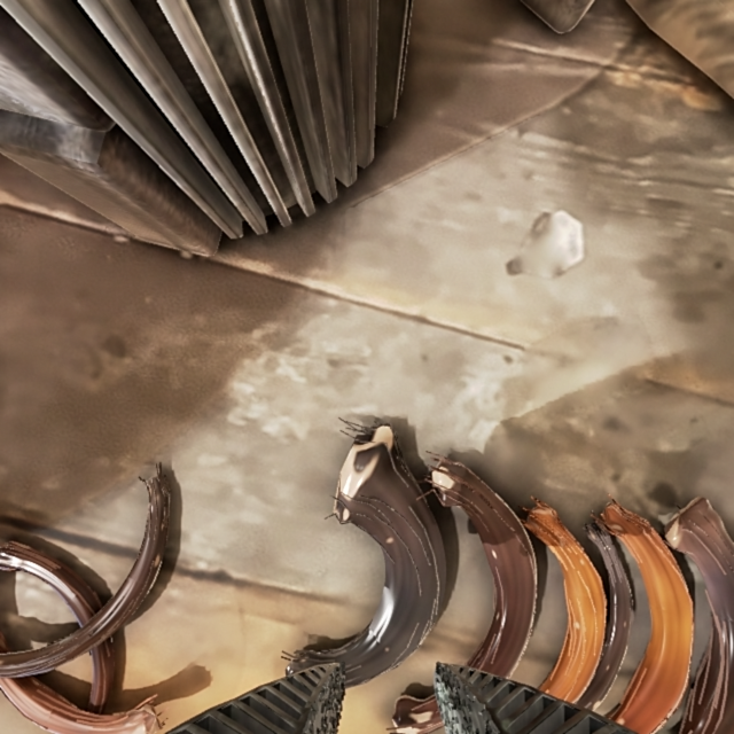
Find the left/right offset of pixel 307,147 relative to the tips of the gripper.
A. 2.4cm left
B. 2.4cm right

A

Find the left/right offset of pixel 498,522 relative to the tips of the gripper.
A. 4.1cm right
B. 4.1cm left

A

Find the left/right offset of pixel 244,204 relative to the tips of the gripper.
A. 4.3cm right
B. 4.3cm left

B

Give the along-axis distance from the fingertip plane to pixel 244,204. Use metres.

0.011m

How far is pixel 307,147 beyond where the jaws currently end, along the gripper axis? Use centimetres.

1.0cm

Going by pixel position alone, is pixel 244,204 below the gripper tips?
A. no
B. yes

A

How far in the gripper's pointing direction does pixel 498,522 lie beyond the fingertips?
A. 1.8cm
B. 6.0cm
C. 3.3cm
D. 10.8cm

C

